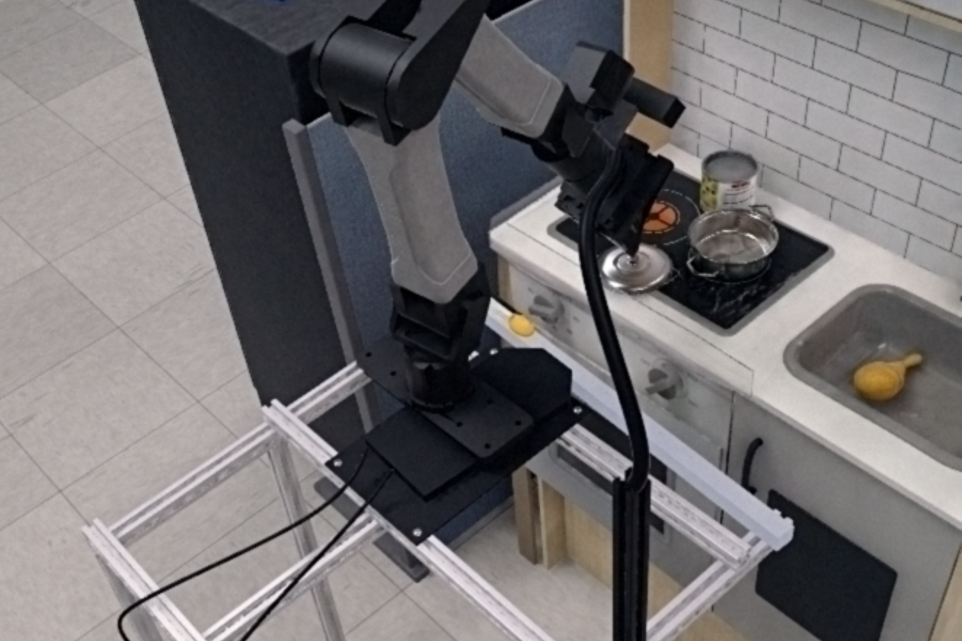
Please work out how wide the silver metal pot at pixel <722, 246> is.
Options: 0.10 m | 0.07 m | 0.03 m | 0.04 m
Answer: 0.10 m
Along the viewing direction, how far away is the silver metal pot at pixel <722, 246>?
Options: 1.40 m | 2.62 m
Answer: 1.40 m
